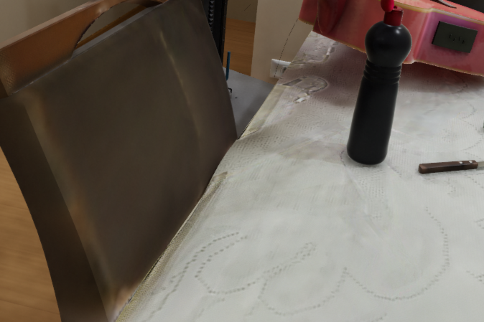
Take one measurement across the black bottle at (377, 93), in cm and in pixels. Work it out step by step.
Real size ≈ 22.1 cm
Endpoints: (364, 164), (391, 25)
Apparent size = √((391 − 364)² + (164 − 25)²) = 142 px
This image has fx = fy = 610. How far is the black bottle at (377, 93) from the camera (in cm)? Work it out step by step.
Distance = focal length × real size ÷ apparent size = 610 × 22.1 ÷ 142 = 94.9 cm
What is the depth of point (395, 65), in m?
0.889
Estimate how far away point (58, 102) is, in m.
0.595
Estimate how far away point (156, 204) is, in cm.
73.9
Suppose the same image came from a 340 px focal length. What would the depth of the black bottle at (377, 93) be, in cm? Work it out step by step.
Distance = focal length × real size ÷ apparent size = 340 × 22.1 ÷ 142 = 52.9 cm
